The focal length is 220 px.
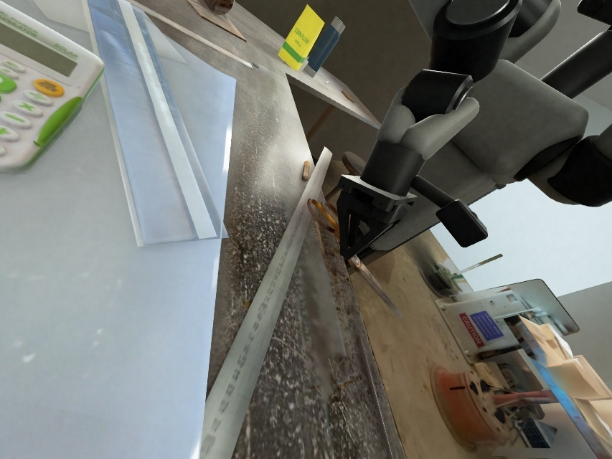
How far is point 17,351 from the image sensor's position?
4.21 inches

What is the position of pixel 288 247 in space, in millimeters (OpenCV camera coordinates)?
(-25, 24, 282)

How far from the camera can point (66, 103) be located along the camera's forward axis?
0.175m

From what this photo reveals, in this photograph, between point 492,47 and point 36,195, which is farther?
point 492,47

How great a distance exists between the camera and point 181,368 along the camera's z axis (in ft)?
0.470

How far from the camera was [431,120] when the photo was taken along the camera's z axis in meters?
0.222

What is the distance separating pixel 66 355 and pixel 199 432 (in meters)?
0.088

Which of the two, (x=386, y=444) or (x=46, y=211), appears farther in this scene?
(x=386, y=444)

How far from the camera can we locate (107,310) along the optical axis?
13.8 centimetres

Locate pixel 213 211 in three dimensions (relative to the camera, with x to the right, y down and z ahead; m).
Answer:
(-0.102, -0.019, 0.232)

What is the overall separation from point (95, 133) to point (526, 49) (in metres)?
0.699

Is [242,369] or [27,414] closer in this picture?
[27,414]

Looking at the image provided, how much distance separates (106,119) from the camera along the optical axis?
218 millimetres

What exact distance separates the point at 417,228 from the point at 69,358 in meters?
0.577

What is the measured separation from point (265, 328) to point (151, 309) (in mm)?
94

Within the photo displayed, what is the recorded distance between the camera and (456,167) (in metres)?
0.453

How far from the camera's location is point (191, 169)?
0.243 m

